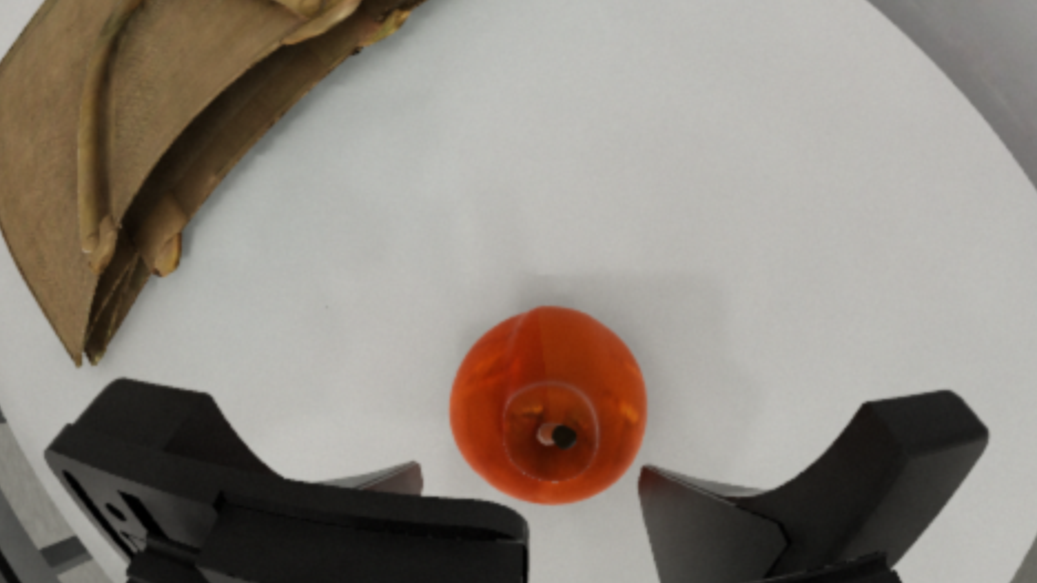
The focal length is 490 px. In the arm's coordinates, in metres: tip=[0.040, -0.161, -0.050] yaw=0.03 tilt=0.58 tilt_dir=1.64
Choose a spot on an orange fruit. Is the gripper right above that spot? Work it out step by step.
Orange fruit: pixel (581, 406)
Going straight down, the gripper lands at: (531, 472)
Gap right in the picture ≈ 0.016 m
Gap up in the picture ≈ 0.026 m
Picture right, in the arm's axes = (cos(yaw), sin(yaw)) = (cos(0.03), sin(0.03)) = (1.000, 0.030)
Picture up, in the arm's axes = (-sin(yaw), cos(yaw)) = (-0.030, 1.000)
Move = gap right × picture right + gap up × picture up = 0.016 × (1.000, 0.030) + 0.026 × (-0.030, 1.000) = (0.015, 0.026) m
Target = tip + move = (0.040, -0.161) + (0.015, 0.026) = (0.055, -0.135) m
Length of the move = √(0.015² + 0.026²) = 0.030 m
Lined up (within 0.02 m)? 0.030 ≥ 0.02, so no
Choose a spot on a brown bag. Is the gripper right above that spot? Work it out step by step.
Brown bag: pixel (185, 27)
Going straight down, the gripper lands at: (531, 472)
Gap right in the picture ≈ -0.198 m
Gap up in the picture ≈ 0.205 m
Picture right, in the arm's axes = (cos(yaw), sin(yaw)) = (cos(0.03), sin(0.03)) = (1.000, 0.030)
Picture up, in the arm's axes = (-sin(yaw), cos(yaw)) = (-0.030, 1.000)
Move = gap right × picture right + gap up × picture up = -0.198 × (1.000, 0.030) + 0.205 × (-0.030, 1.000) = (-0.204, 0.199) m
Target = tip + move = (0.040, -0.161) + (-0.204, 0.199) = (-0.164, 0.038) m
Length of the move = √((-0.204)² + 0.199²) = 0.285 m
Lined up (within 0.02 m)? 0.285 ≥ 0.02, so no
